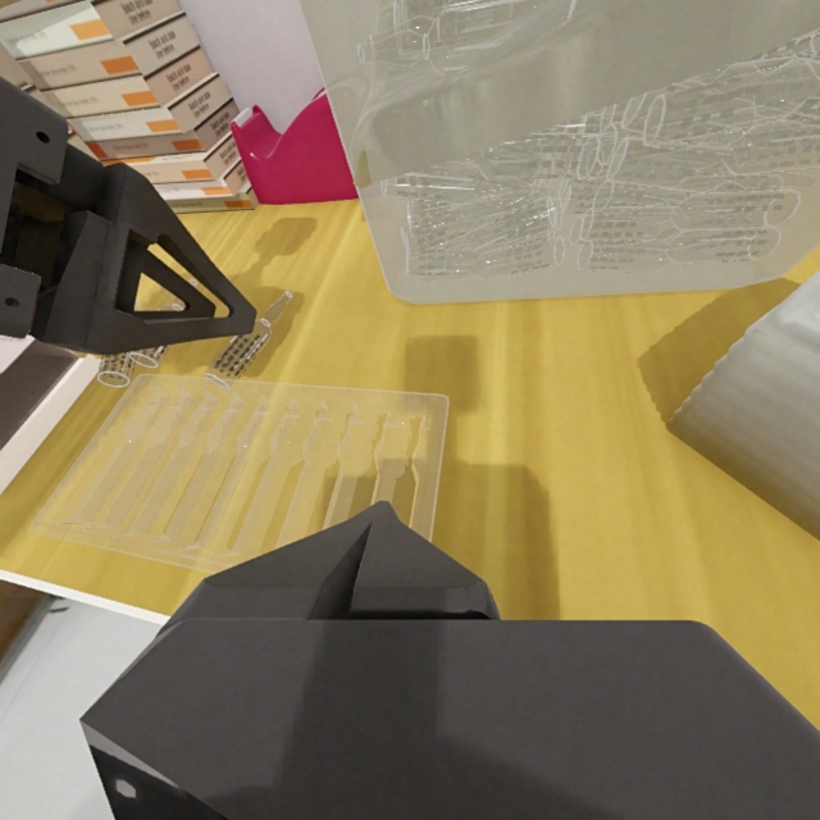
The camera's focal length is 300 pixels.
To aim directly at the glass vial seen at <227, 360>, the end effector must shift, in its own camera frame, up.
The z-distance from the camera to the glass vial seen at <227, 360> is 7 inches.
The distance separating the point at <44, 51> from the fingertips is 16 inches.
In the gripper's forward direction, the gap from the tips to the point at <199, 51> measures 8 inches.
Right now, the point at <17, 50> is 17 inches from the gripper tips.
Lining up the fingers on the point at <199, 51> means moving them 7 inches left and 12 inches up.
